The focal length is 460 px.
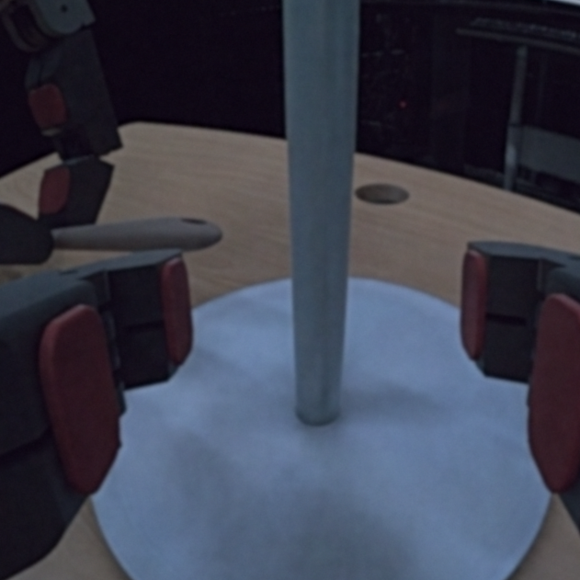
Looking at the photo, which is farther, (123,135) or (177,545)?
(123,135)

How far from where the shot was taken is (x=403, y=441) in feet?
0.573

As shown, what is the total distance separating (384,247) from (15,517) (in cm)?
29.7

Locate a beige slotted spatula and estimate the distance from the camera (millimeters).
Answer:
(135,238), 216 millimeters

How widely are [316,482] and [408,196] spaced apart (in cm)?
30.6

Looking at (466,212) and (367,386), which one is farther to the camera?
(466,212)

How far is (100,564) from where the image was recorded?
0.480 feet

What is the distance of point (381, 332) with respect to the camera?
232 millimetres

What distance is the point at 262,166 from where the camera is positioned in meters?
0.483

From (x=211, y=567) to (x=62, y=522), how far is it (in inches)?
3.63

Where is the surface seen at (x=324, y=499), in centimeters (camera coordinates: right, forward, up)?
(1.3, 15.6, -7.7)

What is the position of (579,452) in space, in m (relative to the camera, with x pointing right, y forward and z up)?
(0.047, 0.060, -0.025)

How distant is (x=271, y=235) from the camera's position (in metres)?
0.350

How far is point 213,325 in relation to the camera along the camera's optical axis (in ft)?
0.813

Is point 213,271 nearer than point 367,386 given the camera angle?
No

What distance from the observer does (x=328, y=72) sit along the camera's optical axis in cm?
10.6

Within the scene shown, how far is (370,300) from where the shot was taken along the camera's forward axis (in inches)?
10.11

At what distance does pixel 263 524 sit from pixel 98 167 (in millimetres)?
241
